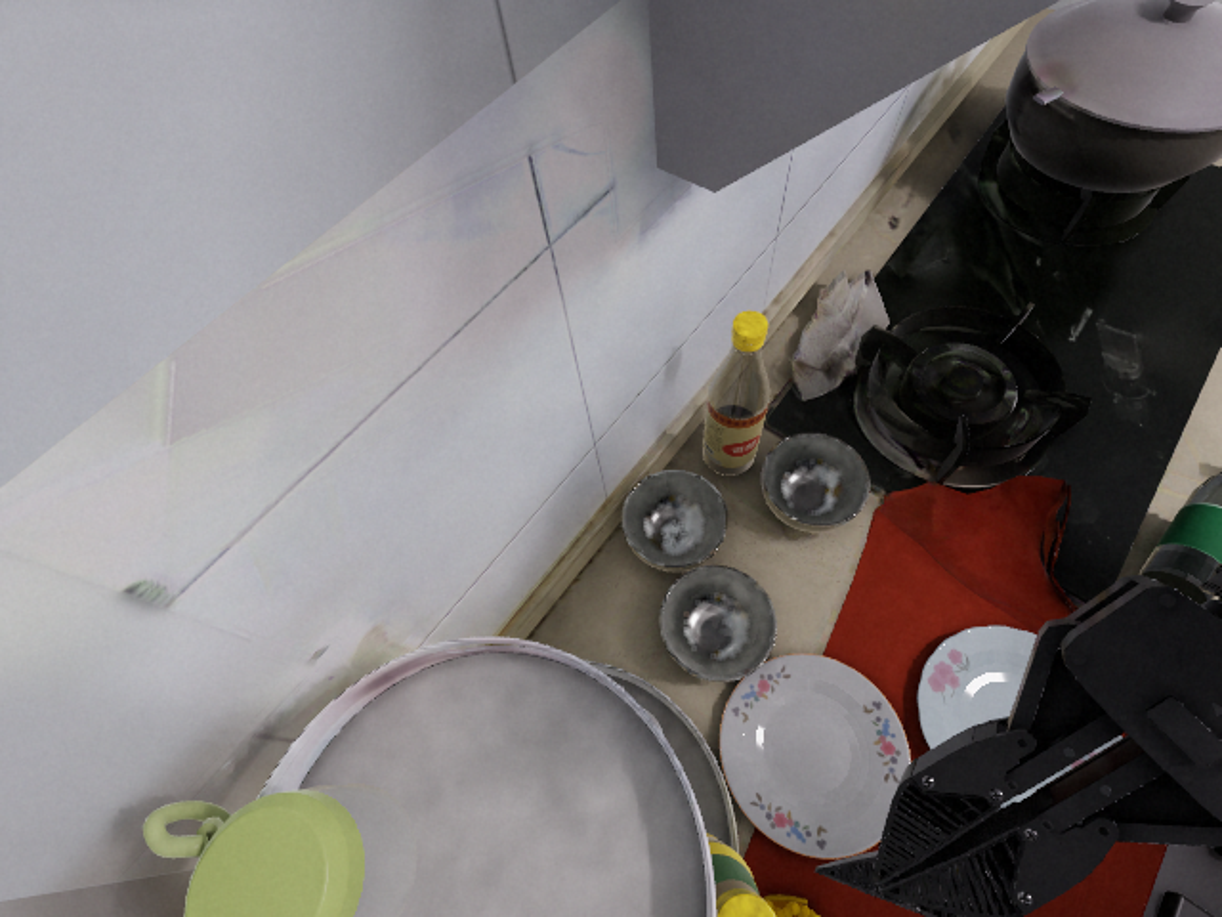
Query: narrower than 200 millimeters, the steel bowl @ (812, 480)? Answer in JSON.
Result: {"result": true}
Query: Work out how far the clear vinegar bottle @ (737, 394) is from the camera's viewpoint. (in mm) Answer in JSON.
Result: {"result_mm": 593}
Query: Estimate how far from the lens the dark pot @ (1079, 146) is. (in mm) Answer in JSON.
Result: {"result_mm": 729}
